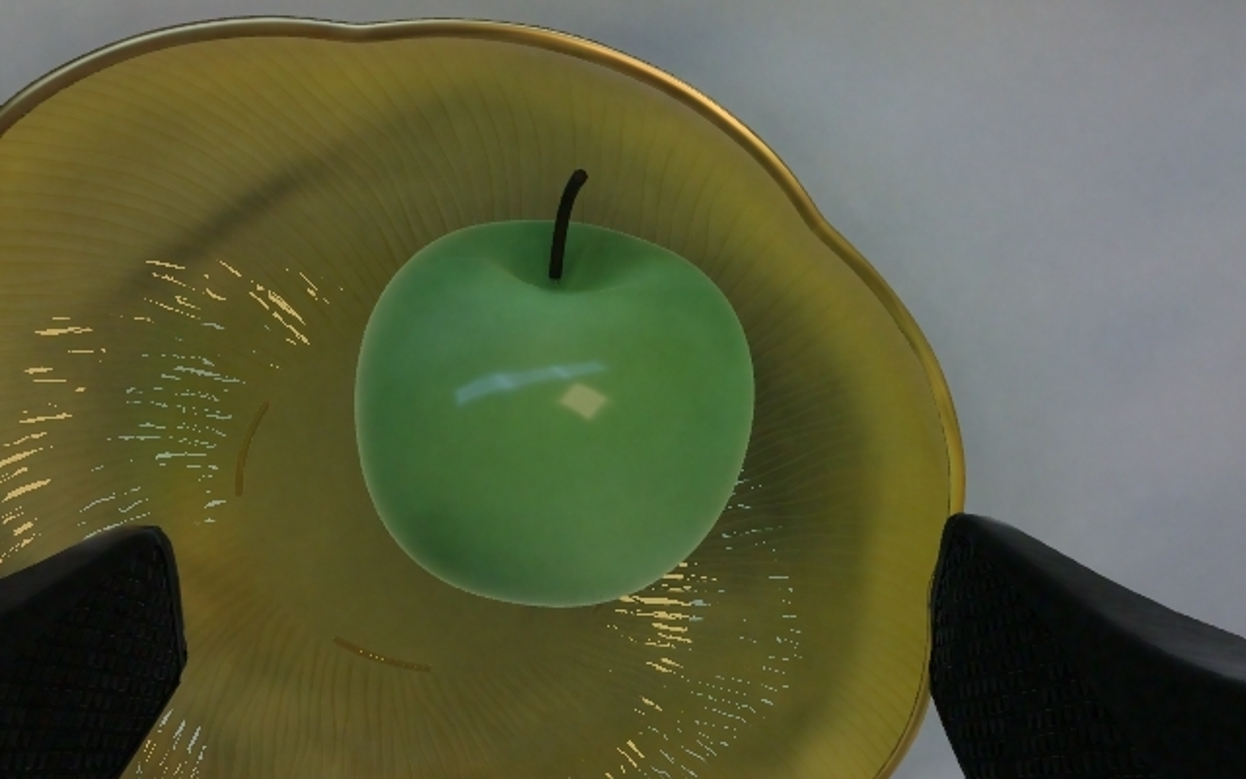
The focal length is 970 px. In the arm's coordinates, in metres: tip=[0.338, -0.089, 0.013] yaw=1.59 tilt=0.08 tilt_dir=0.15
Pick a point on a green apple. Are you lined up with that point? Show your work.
Green apple: pixel (585, 347)
Going straight down, the gripper lands at: (557, 496)
Gap right in the image ≈ 0.004 m
Gap up in the image ≈ 0.022 m
Image right, in the arm's axes = (cos(yaw), sin(yaw)) = (cos(1.59), sin(1.59)) = (-0.019, 1.000)
Image up, in the arm's axes = (-sin(yaw), cos(yaw)) = (-1.000, -0.019)
Move = gap right * image right + gap up * image up = 0.004 * (-0.019, 1.000) + 0.022 * (-1.000, -0.019) = (-0.022, 0.004) m
Target = tip + move = (0.338, -0.089) + (-0.022, 0.004) = (0.316, -0.085) m
Length of the move = sqrt((-0.022)^2 + 0.004^2) = 0.022 m
Lined up (within 0.02 m)? 0.022 >= 0.02, so no
